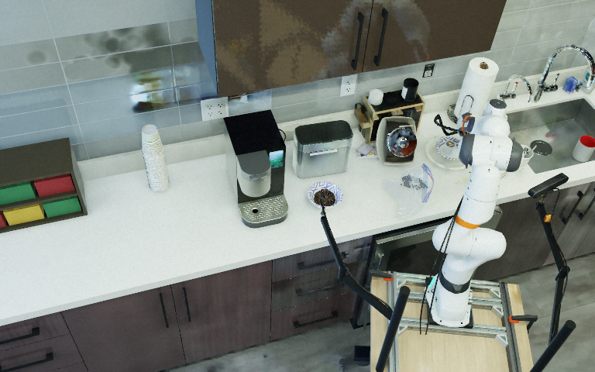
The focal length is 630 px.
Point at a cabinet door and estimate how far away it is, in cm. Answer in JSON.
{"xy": [132, 339], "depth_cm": 269.0}
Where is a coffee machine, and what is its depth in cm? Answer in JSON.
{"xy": [257, 169], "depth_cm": 237.6}
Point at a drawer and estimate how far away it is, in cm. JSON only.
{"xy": [323, 257], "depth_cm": 268.8}
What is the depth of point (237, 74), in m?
2.168
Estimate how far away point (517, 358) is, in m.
2.339
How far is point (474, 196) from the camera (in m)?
2.118
